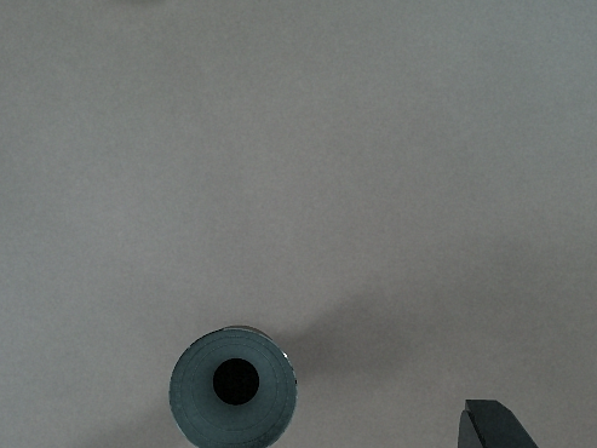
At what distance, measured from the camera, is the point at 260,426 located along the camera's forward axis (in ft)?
1.090

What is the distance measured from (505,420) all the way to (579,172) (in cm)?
33.4

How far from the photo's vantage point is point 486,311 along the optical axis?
44.0cm

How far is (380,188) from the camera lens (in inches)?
17.39

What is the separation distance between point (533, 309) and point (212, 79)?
0.201 metres

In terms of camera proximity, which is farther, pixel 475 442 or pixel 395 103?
pixel 395 103

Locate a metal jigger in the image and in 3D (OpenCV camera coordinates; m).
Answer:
[230,417], at (-0.027, 0.078, 0.350)

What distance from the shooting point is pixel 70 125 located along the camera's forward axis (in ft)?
1.429

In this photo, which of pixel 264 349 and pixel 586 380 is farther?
pixel 586 380

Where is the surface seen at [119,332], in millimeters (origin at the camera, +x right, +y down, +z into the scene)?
(-89, 54, 430)

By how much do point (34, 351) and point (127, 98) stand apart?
134 millimetres

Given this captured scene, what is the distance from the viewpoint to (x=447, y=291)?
1.443ft

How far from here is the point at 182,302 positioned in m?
0.433

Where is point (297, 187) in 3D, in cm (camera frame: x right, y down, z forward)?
(-0.1, -1.9, 43.9)

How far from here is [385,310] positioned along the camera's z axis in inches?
17.23

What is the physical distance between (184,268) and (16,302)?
0.277 feet

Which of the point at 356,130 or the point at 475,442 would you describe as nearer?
the point at 475,442

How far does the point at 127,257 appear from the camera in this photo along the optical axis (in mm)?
433
